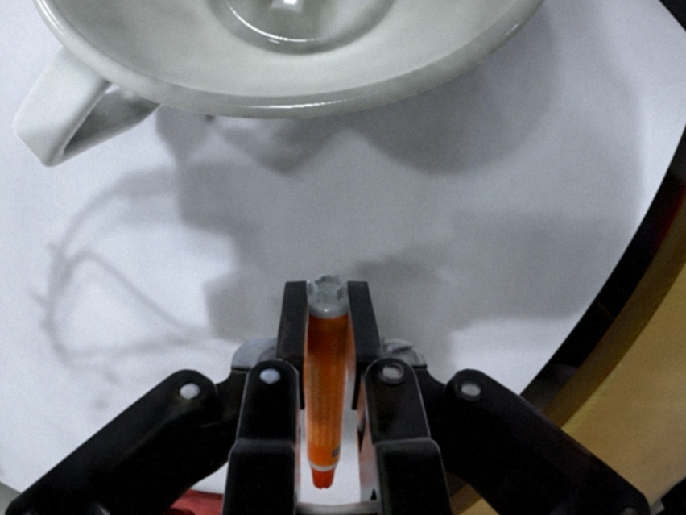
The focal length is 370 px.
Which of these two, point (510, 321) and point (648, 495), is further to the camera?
point (648, 495)

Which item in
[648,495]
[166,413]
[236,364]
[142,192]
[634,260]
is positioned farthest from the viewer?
[634,260]

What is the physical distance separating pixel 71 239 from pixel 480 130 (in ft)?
0.653

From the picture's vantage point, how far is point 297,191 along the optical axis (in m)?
0.149

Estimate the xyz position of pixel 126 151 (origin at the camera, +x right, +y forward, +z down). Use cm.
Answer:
(-9.1, 13.3, -4.6)

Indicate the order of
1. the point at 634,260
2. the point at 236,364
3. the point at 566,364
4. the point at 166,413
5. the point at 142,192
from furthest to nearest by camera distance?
the point at 566,364, the point at 634,260, the point at 142,192, the point at 236,364, the point at 166,413

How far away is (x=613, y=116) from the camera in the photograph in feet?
0.449

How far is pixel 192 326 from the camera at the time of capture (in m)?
0.180

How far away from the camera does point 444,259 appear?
17.0 centimetres

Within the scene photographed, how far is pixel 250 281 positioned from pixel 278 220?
35 millimetres

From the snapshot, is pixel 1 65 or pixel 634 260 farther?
pixel 634 260

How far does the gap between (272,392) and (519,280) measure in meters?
0.152

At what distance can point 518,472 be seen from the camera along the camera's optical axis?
64 mm

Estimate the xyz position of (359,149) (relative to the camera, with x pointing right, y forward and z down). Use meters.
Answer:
(0.007, 0.142, -0.043)

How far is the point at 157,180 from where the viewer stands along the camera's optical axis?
0.141 m

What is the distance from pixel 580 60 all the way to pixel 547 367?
141.5 centimetres

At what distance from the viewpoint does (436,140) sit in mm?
142

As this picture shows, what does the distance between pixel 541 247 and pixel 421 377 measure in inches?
4.80

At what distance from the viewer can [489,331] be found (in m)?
0.195

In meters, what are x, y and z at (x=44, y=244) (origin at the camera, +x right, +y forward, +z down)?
(-0.157, 0.149, -0.009)

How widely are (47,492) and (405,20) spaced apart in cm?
13.7

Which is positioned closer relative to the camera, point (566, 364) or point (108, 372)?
point (108, 372)

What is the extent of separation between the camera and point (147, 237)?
154 millimetres
